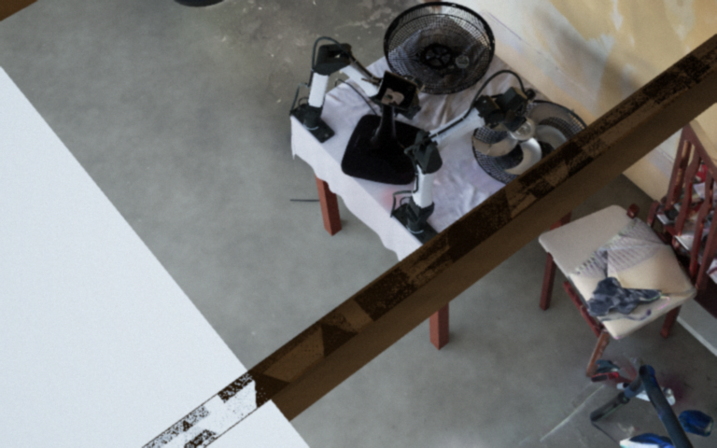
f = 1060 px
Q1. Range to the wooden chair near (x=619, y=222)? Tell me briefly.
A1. Looks like 412 centimetres.

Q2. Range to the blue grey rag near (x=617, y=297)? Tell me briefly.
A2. Looks like 390 centimetres.

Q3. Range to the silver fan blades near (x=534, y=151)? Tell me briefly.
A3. Looks like 384 centimetres.

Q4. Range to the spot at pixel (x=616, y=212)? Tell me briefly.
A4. Looks like 415 centimetres.

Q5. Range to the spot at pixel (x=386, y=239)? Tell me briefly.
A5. Looks like 395 centimetres.

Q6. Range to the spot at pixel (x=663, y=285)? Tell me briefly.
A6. Looks like 395 centimetres.

